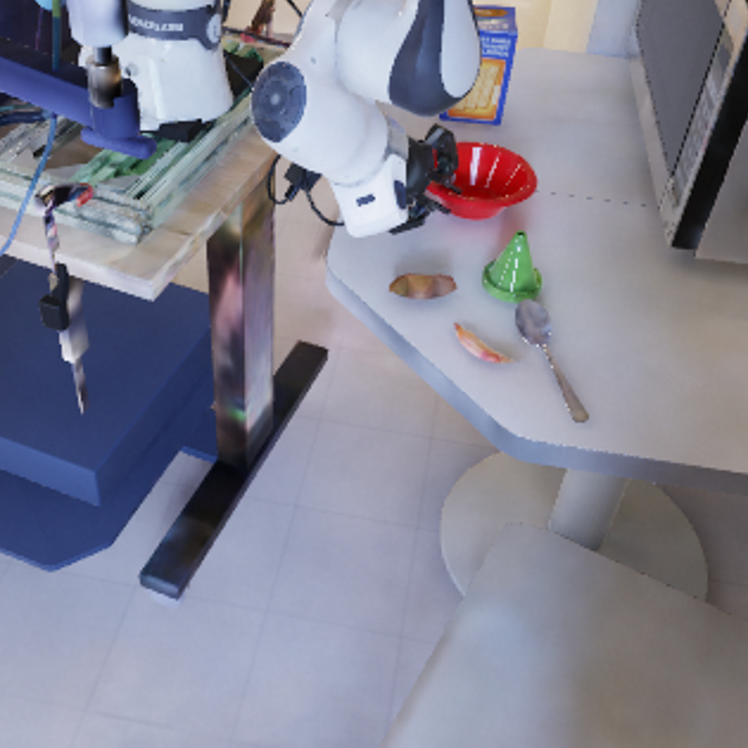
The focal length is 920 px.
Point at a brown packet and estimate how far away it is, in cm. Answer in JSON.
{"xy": [421, 283], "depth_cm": 101.4}
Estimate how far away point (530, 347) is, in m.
0.977
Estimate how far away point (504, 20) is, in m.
1.272
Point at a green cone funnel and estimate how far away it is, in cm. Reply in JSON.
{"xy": [506, 283], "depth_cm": 102.7}
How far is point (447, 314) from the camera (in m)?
1.011
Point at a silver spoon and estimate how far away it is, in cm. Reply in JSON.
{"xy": [528, 314], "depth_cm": 99.5}
